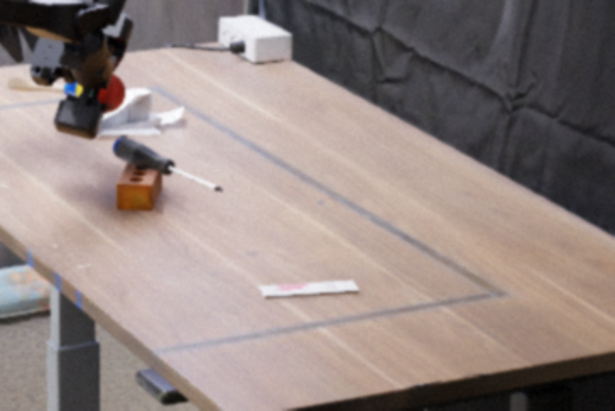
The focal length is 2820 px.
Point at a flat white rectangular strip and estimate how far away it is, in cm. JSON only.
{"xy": [286, 290], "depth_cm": 358.8}
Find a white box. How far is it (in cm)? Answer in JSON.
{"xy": [252, 48], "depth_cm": 460.7}
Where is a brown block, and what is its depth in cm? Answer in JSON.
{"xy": [132, 190], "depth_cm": 389.2}
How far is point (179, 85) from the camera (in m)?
4.498
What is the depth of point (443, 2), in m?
4.393
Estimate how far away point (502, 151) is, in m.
4.215
